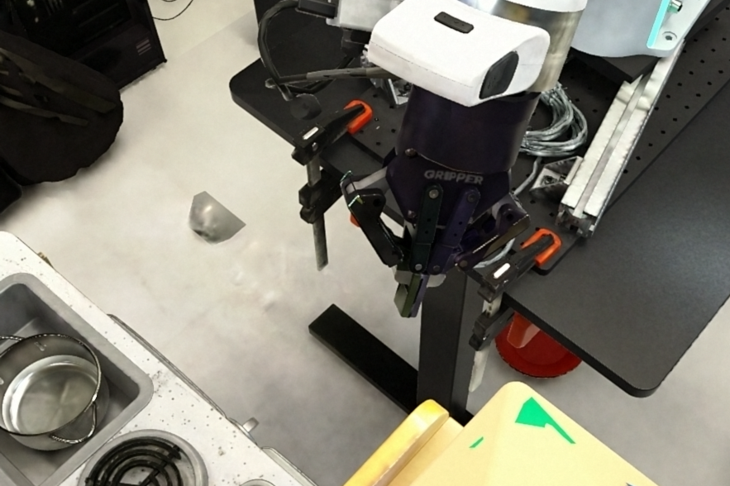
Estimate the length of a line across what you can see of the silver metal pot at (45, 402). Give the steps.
True span ≈ 13.4 cm
Edges: (54, 333), (54, 449)
Span in the image = 449 - 333 = 116 px
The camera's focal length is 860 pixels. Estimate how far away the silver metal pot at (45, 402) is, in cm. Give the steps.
Depth = focal length * true span / span in the image = 860 * 13.4 / 116 = 99.3 cm
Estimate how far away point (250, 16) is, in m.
2.08
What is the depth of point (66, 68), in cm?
165.8
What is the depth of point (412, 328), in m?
1.66
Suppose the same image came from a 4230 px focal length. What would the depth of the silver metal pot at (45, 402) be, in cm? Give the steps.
Depth = focal length * true span / span in the image = 4230 * 13.4 / 116 = 488.6 cm
